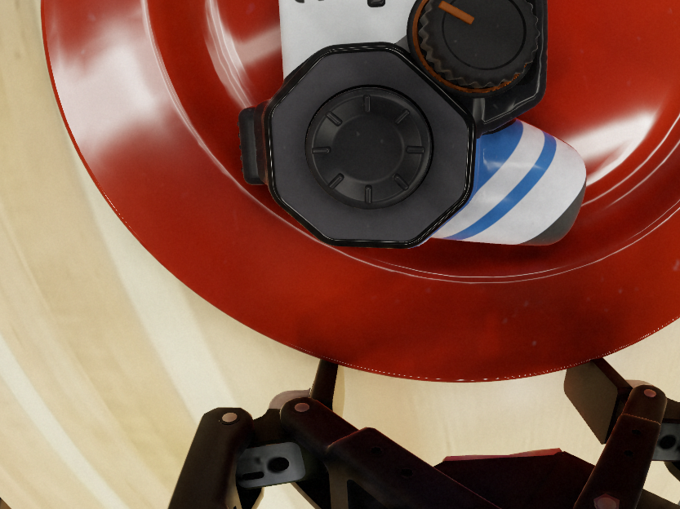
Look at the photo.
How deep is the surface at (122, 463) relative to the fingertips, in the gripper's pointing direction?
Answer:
About 1.7 centimeters.
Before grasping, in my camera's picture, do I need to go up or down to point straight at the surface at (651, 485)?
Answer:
Down.
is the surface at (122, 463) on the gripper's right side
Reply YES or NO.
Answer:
NO.
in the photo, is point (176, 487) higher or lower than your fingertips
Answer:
Lower.
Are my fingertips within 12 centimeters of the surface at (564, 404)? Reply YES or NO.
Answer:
YES.
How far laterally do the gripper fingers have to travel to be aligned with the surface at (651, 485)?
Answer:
Right 14.9 centimeters.
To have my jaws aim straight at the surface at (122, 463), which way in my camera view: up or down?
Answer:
Down.
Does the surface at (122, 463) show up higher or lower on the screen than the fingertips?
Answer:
Lower.
